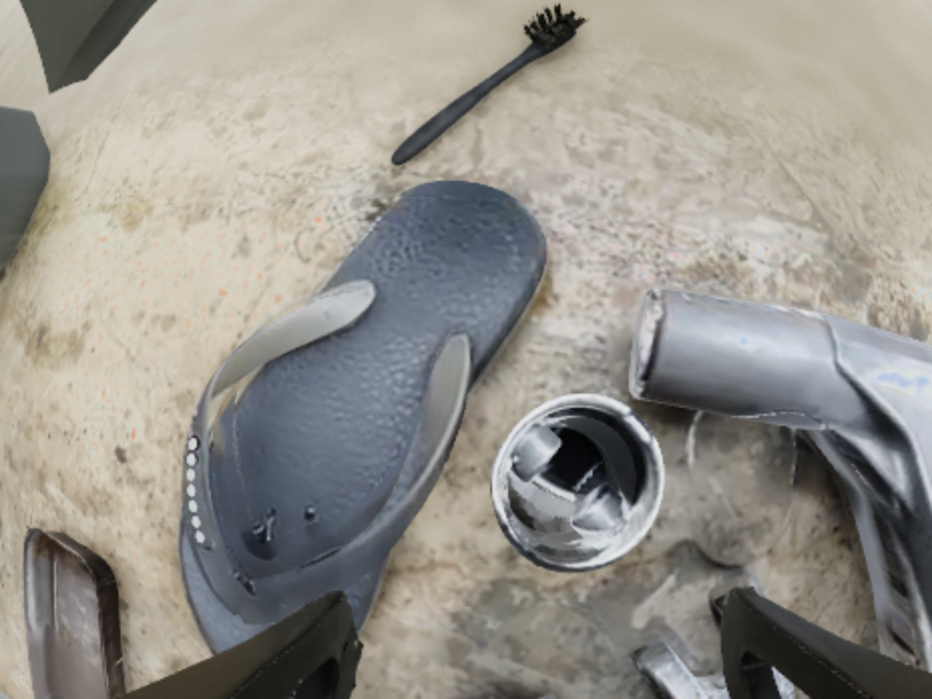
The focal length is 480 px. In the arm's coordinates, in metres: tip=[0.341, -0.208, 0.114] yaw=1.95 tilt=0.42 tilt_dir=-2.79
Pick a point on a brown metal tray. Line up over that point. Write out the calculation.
Brown metal tray: at (69, 611)
Where the gripper would land: (532, 558)
Offset right in the picture ~ -0.306 m
Offset up in the picture ~ -0.088 m
Picture right, in the arm's axes = (cos(yaw), sin(yaw)) = (cos(1.95), sin(1.95)) = (-0.370, 0.929)
Picture up, in the arm's axes = (-sin(yaw), cos(yaw)) = (-0.929, -0.370)
Move = offset right * picture right + offset up * picture up = -0.306 * (-0.370, 0.929) + (-0.088) * (-0.929, -0.370) = (0.195, -0.252) m
New position = tip + move = (0.341, -0.208) + (0.195, -0.252) = (0.536, -0.460) m
Distance to move = sqrt(0.195**2 + (-0.252)**2) = 0.319 m
Lined up already (within 0.02 m)? 0.319 >= 0.02, so no
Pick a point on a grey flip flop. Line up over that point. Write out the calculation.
Grey flip flop: at (308, 469)
Where the gripper would land: (532, 558)
Offset right in the picture ~ -0.098 m
Offset up in the picture ~ 0.024 m
Picture right, in the arm's axes = (cos(yaw), sin(yaw)) = (cos(1.95), sin(1.95)) = (-0.370, 0.929)
Picture up, in the arm's axes = (-sin(yaw), cos(yaw)) = (-0.929, -0.370)
Move = offset right * picture right + offset up * picture up = -0.098 * (-0.370, 0.929) + 0.024 * (-0.929, -0.370) = (0.014, -0.100) m
New position = tip + move = (0.341, -0.208) + (0.014, -0.100) = (0.355, -0.308) m
Distance to move = sqrt(0.014**2 + (-0.100)**2) = 0.101 m
Lined up already (within 0.02 m)? 0.101 >= 0.02, so no
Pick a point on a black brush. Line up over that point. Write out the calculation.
Black brush: at (436, 127)
Where the gripper would land: (532, 558)
Offset right in the picture ~ -0.048 m
Offset up in the picture ~ 0.197 m
Picture right, in the arm's axes = (cos(yaw), sin(yaw)) = (cos(1.95), sin(1.95)) = (-0.370, 0.929)
Picture up, in the arm's axes = (-sin(yaw), cos(yaw)) = (-0.929, -0.370)
Move = offset right * picture right + offset up * picture up = -0.048 * (-0.370, 0.929) + 0.197 * (-0.929, -0.370) = (-0.165, -0.117) m
New position = tip + move = (0.341, -0.208) + (-0.165, -0.117) = (0.176, -0.325) m
Distance to move = sqrt((-0.165)**2 + (-0.117)**2) = 0.202 m
Lined up already (within 0.02 m)? 0.202 >= 0.02, so no
